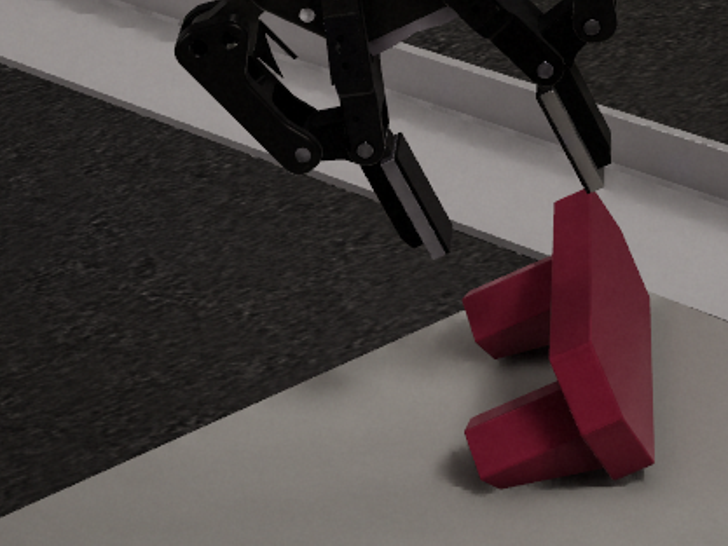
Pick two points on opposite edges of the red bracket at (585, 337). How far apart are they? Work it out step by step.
Real span ≈ 6.1 cm
Opposite edges: (475, 341), (650, 336)
Span in pixels = √((650 − 475)² + (341 − 336)²) = 175 px
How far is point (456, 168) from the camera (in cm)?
156.6
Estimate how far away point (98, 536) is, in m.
1.178
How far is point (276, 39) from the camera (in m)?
1.169
